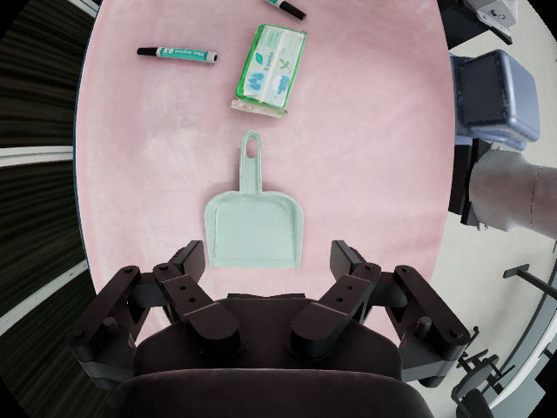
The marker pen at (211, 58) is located 28.3 centimeters from the end effector's fingertips.
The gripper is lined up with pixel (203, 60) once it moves 9.6 centimeters left and 21.3 centimeters up.
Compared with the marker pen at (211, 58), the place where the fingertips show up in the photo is lower.
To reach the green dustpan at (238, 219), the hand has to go left.
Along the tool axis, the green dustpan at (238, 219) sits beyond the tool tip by 17.7 centimeters.
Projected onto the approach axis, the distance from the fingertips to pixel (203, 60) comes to 17.4 centimeters.
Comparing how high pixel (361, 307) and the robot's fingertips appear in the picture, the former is lower.
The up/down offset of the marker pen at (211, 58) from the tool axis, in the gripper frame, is 21.2 centimeters up.
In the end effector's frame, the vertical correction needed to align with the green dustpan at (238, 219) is 2.9 centimeters down.
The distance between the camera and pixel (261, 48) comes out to 22.9 centimeters.
